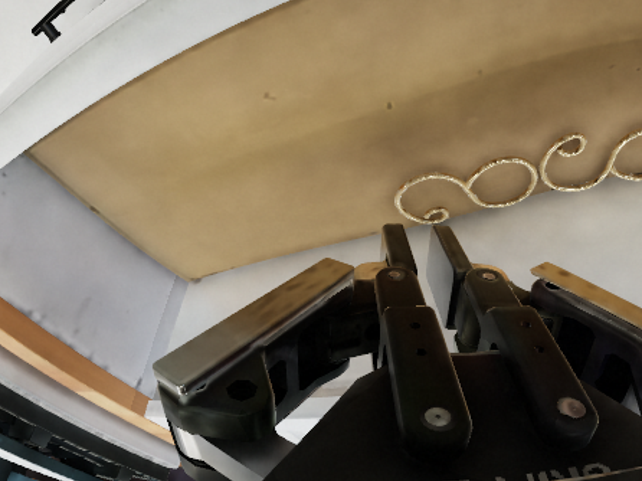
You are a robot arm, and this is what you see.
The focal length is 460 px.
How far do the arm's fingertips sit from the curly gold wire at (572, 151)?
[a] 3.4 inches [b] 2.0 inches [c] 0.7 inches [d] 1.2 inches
a
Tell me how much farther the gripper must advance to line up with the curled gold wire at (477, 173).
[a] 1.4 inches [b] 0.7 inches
a
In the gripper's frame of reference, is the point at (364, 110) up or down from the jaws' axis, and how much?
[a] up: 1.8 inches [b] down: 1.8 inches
a
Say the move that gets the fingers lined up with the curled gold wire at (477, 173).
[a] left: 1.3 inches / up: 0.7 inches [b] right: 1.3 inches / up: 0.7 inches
b
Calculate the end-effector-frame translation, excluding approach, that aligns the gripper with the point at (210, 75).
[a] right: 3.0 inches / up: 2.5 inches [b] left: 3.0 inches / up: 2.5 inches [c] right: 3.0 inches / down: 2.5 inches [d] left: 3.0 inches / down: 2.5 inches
b
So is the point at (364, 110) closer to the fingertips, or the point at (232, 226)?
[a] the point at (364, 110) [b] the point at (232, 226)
a
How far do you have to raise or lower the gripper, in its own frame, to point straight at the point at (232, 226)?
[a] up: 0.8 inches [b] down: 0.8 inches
b
